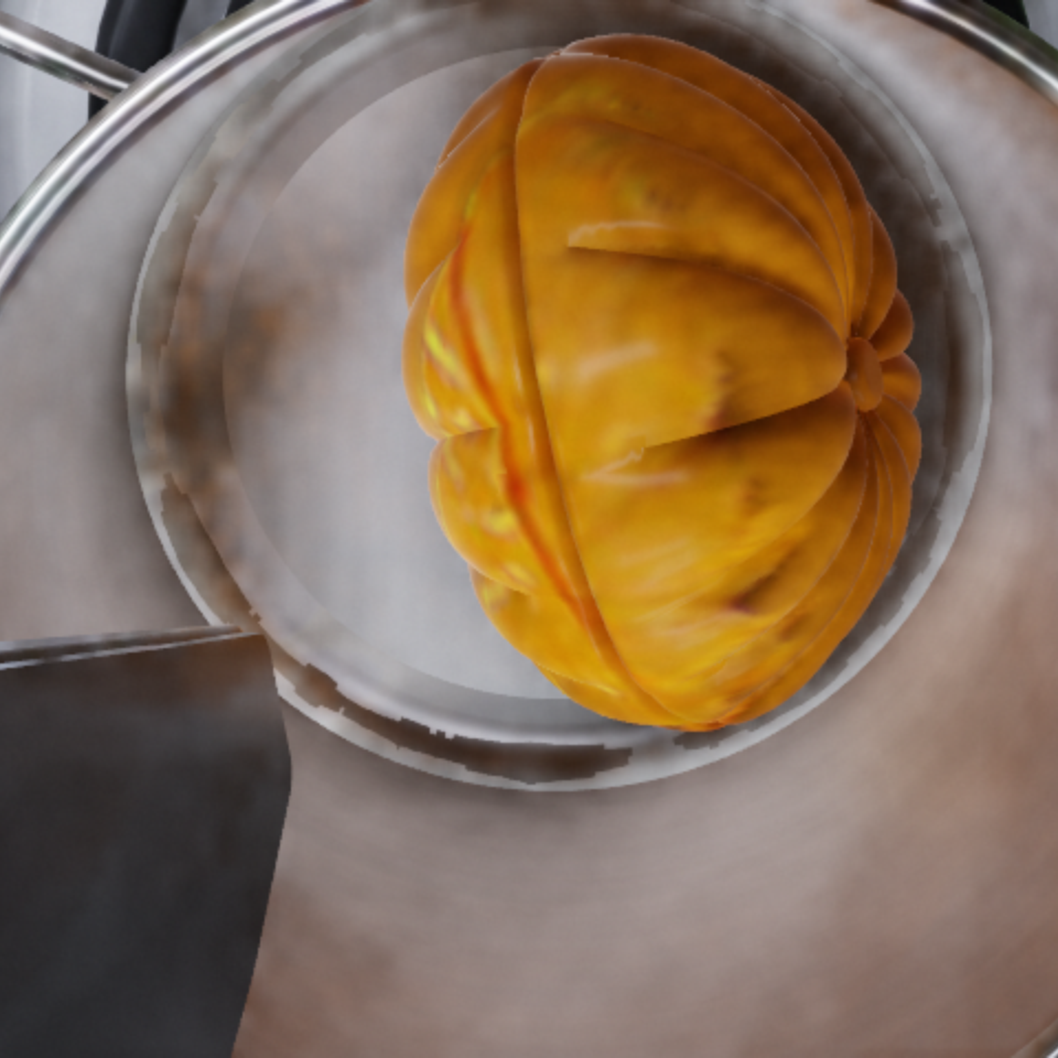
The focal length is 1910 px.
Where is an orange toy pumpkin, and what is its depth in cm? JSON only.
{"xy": [679, 294], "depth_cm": 13.4}
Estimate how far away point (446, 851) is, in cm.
17.9
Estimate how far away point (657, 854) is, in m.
0.182
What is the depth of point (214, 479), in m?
0.183
